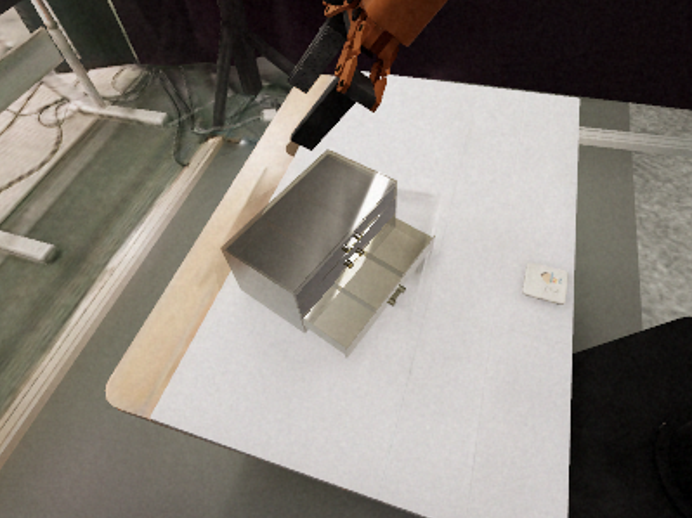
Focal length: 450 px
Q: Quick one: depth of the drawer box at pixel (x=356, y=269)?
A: 668 mm
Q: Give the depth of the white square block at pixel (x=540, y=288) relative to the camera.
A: 629 mm
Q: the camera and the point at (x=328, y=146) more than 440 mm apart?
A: yes
